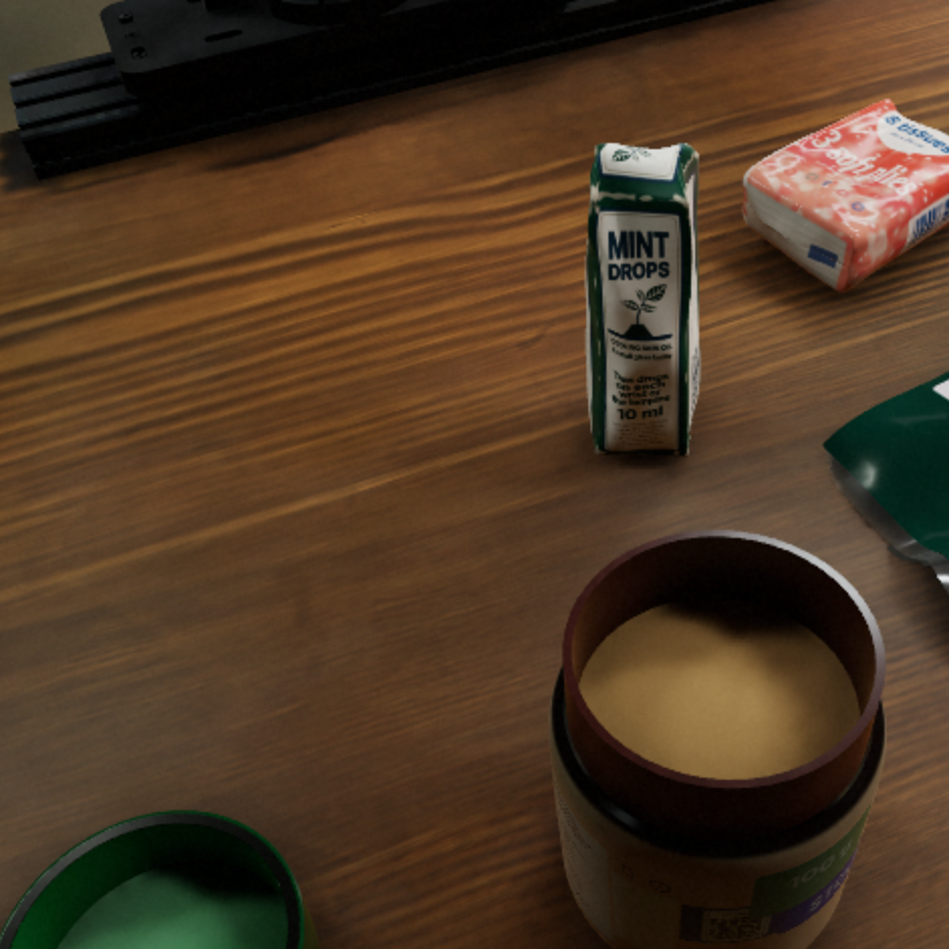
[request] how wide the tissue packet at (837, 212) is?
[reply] 7.6 cm
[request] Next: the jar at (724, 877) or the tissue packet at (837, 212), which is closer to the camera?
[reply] the jar
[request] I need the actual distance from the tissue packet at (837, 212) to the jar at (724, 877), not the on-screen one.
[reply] 26.6 cm
